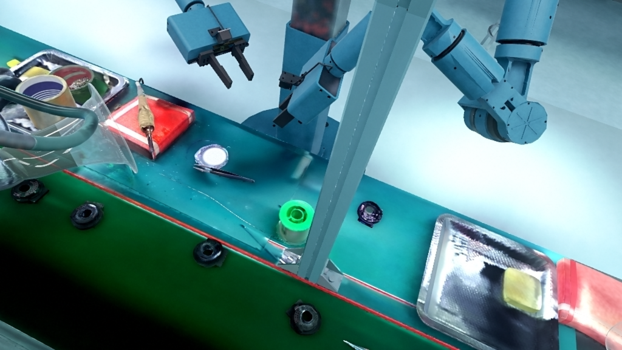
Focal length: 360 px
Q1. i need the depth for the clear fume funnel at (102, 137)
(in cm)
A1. around 61.4 cm

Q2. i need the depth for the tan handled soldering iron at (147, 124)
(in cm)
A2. around 72.6 cm

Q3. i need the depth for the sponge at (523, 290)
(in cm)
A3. around 66.5 cm

